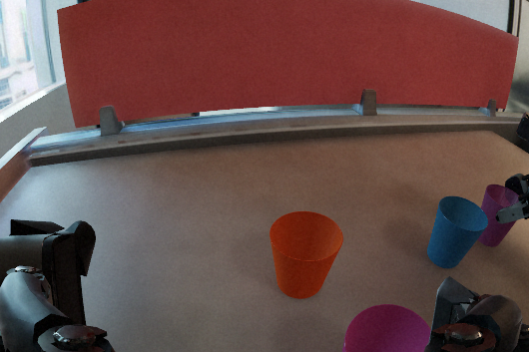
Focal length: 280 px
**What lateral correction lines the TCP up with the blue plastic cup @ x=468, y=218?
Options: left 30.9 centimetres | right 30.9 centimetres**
right 30.9 centimetres

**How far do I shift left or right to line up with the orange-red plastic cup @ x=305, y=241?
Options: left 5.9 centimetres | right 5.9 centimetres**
right 5.9 centimetres

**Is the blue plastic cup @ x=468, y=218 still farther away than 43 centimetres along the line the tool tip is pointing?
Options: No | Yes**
No

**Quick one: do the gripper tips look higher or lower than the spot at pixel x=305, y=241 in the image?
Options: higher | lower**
lower

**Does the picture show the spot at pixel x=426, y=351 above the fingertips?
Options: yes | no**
no

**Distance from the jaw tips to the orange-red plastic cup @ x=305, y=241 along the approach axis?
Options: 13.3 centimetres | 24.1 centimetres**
24.1 centimetres

